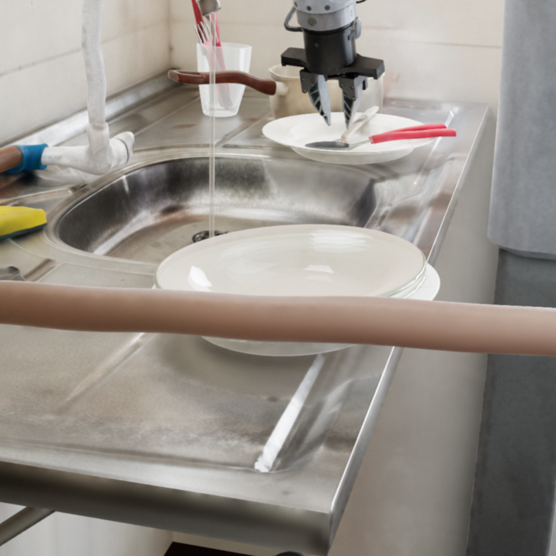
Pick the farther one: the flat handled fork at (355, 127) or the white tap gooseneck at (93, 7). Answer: The flat handled fork.
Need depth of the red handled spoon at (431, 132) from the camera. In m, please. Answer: 1.37 m.
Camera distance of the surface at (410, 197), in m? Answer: 1.25 m.
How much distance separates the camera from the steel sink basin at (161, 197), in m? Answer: 1.40 m.
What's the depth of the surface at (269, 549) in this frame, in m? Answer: 2.11 m.
